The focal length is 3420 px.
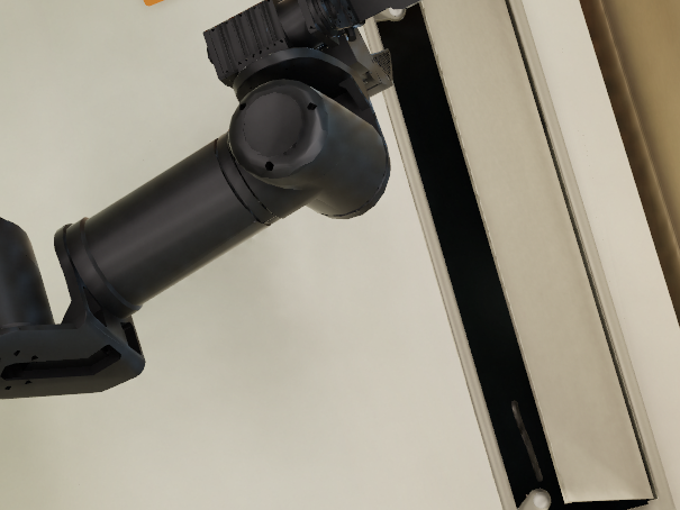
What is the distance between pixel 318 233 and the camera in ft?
9.28

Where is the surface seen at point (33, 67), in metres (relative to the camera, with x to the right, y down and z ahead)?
(-0.254, -0.155, 2.828)

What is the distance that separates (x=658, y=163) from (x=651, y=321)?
0.453ft

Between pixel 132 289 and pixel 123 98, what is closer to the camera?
pixel 132 289

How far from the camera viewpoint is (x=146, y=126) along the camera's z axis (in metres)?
2.83

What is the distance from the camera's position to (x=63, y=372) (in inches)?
98.04

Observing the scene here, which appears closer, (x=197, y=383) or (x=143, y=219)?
(x=143, y=219)

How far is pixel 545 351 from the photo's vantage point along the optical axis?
2.78 metres

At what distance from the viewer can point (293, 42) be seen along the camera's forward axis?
97.91 inches

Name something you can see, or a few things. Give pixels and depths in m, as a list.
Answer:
- cable hatch lid (587, 390): 2.801 m

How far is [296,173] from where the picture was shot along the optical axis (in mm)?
2425

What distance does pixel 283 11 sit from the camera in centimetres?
248.6

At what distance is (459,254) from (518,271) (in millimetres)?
166

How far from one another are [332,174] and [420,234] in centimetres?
39.7

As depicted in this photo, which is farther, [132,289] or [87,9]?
[87,9]

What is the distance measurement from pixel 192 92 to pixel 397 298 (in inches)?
9.51

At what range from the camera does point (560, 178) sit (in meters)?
2.88

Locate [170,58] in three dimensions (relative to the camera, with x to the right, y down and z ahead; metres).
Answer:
(-0.141, -0.163, 2.847)
